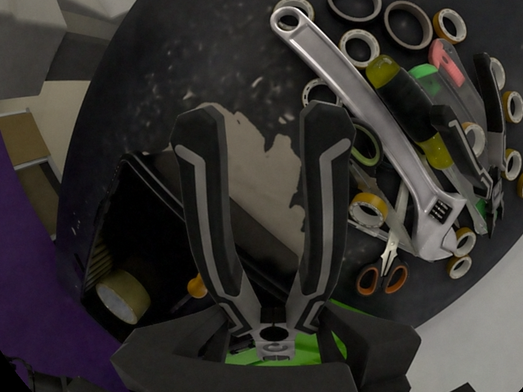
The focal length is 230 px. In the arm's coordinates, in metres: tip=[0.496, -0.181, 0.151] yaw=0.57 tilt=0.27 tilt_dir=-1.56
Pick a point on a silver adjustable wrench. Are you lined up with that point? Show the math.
Silver adjustable wrench: at (335, 70)
Where the gripper would land: (289, 223)
Offset right in the image ≈ 0.037 m
Offset up in the image ≈ 0.146 m
Image right, in the arm's axes = (cos(yaw), sin(yaw)) = (cos(0.57), sin(0.57)) = (0.842, 0.540)
Image up, in the arm's axes = (-sin(yaw), cos(yaw)) = (-0.540, 0.842)
Move = offset right · image right + offset up · image up = 0.037 · (0.842, 0.540) + 0.146 · (-0.540, 0.842) = (-0.048, 0.143) m
Target = tip + move = (0.496, -0.181) + (-0.048, 0.143) = (0.448, -0.038) m
Length of the move = √((-0.048)² + 0.143²) = 0.151 m
Lined up (within 0.02 m)? 0.151 ≥ 0.02, so no
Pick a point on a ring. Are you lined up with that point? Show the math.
Ring: at (409, 8)
Where the gripper would land: (289, 223)
Offset right in the image ≈ 0.113 m
Offset up in the image ≈ 0.220 m
Image right, in the arm's axes = (cos(yaw), sin(yaw)) = (cos(0.57), sin(0.57)) = (0.842, 0.540)
Image up, in the arm's axes = (-sin(yaw), cos(yaw)) = (-0.540, 0.842)
Move = offset right · image right + offset up · image up = 0.113 · (0.842, 0.540) + 0.220 · (-0.540, 0.842) = (-0.024, 0.246) m
Target = tip + move = (0.496, -0.181) + (-0.024, 0.246) = (0.472, 0.065) m
Length of the move = √((-0.024)² + 0.246²) = 0.247 m
Lined up (within 0.02 m)? 0.247 ≥ 0.02, so no
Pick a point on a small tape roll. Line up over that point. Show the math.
Small tape roll: at (459, 235)
Where the gripper would land: (289, 223)
Offset right in the image ≈ 0.201 m
Offset up in the image ≈ -0.009 m
Image right, in the arm's axes = (cos(yaw), sin(yaw)) = (cos(0.57), sin(0.57)) = (0.842, 0.540)
Image up, in the arm's axes = (-sin(yaw), cos(yaw)) = (-0.540, 0.842)
Move = offset right · image right + offset up · image up = 0.201 · (0.842, 0.540) + (-0.009) · (-0.540, 0.842) = (0.174, 0.101) m
Target = tip + move = (0.496, -0.181) + (0.174, 0.101) = (0.670, -0.080) m
Length of the move = √(0.174² + 0.101²) = 0.201 m
Lined up to begin with (within 0.02 m)? 0.201 ≥ 0.02, so no
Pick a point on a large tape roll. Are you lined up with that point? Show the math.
Large tape roll: at (119, 286)
Where the gripper would land: (289, 223)
Offset right in the image ≈ -0.258 m
Offset up in the image ≈ -0.132 m
Image right, in the arm's axes = (cos(yaw), sin(yaw)) = (cos(0.57), sin(0.57)) = (0.842, 0.540)
Image up, in the arm's axes = (-sin(yaw), cos(yaw)) = (-0.540, 0.842)
Move = offset right · image right + offset up · image up = -0.258 · (0.842, 0.540) + (-0.132) · (-0.540, 0.842) = (-0.146, -0.250) m
Target = tip + move = (0.496, -0.181) + (-0.146, -0.250) = (0.350, -0.431) m
Length of the move = √((-0.146)² + (-0.250)²) = 0.290 m
Lined up (within 0.02 m)? 0.290 ≥ 0.02, so no
